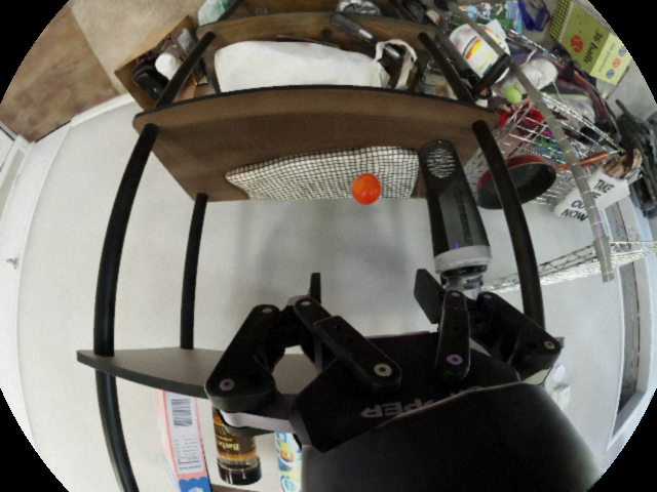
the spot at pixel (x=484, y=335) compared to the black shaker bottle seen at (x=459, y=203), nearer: the spot at pixel (x=484, y=335)
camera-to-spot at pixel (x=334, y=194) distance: 21 in
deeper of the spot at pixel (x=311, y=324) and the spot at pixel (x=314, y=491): the spot at pixel (x=311, y=324)
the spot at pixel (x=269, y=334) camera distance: 4 in
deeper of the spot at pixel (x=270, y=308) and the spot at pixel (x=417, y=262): the spot at pixel (x=417, y=262)
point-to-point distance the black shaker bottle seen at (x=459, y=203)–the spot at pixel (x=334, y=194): 11 in
